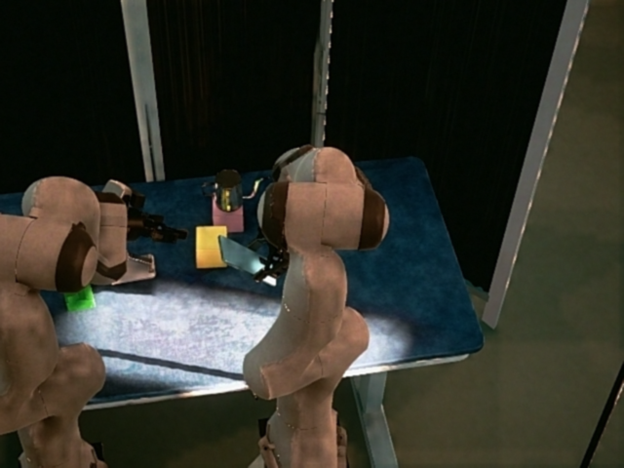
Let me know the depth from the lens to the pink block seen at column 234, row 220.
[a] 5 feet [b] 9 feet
b
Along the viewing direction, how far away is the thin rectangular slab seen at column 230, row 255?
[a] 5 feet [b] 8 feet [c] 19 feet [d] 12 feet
b
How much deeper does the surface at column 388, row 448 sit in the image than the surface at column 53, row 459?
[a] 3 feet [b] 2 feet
a
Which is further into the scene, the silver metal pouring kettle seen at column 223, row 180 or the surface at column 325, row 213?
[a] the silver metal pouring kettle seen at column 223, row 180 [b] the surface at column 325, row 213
a
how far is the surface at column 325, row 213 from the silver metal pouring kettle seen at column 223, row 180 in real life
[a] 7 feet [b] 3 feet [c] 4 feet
b
